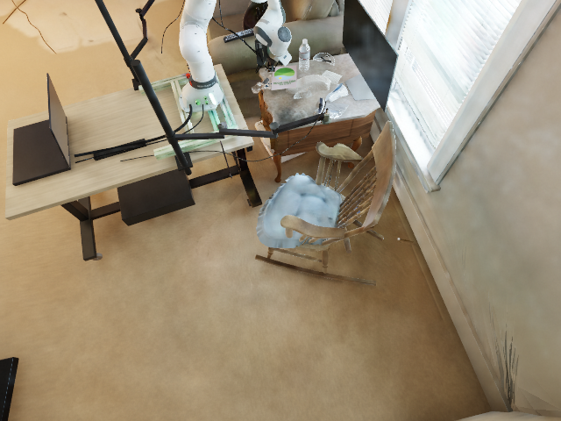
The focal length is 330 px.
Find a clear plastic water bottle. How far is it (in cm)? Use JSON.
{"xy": [303, 58], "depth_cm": 200.8}
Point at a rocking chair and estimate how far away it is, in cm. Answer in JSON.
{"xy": [383, 172], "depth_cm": 138.0}
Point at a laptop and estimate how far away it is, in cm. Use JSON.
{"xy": [36, 146], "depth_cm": 165.0}
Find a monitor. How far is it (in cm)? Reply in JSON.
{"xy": [363, 31], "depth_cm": 172.2}
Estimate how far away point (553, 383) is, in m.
1.22
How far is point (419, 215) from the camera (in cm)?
204.0
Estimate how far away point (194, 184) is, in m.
2.25
